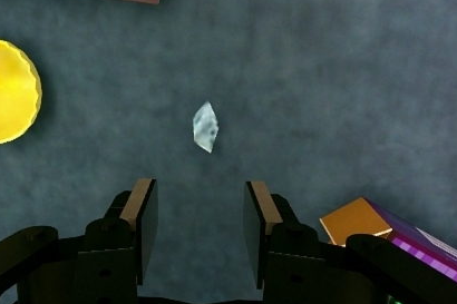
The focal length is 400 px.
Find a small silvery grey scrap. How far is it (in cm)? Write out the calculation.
Pixel: (207, 128)
Opposite edges: (205, 102), (207, 151)
Apparent span = √((207 − 205)² + (151 − 102)²) = 49 px
Real span ≈ 2.6 cm
Distance from the camera = focal length × real span / apparent span = 400 × 2.6 / 49 = 21.2 cm
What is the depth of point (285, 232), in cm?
10.8
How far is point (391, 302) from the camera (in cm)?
18.7
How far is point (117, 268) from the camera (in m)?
0.082
